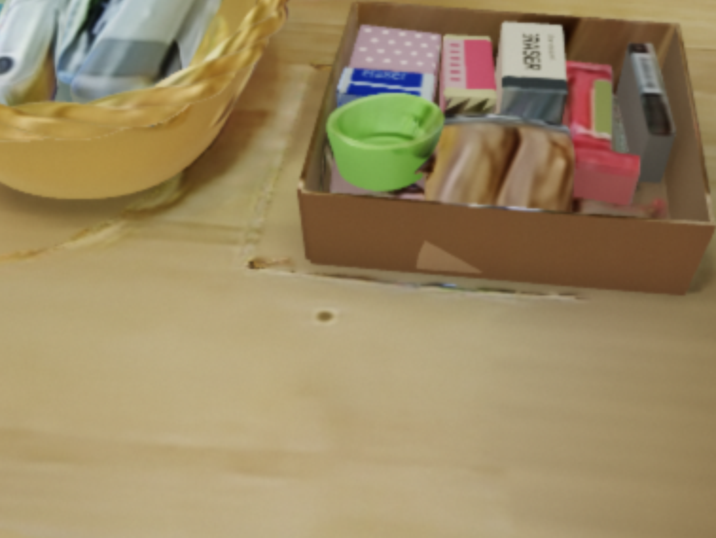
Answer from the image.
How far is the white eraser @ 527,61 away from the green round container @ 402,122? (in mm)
60 millimetres

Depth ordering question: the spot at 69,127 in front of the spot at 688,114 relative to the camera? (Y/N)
Y

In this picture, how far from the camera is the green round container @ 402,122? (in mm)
380 millimetres

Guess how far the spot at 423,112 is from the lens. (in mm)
373 millimetres

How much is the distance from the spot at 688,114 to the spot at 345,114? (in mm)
130 millimetres

